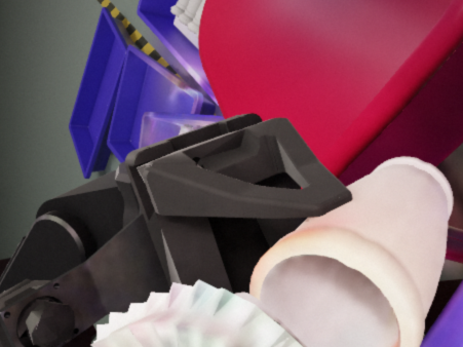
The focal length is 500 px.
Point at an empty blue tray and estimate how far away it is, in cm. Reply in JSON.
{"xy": [124, 48], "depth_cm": 190.2}
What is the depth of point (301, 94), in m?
0.480
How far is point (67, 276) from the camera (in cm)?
20.5
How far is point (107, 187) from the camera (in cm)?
29.0
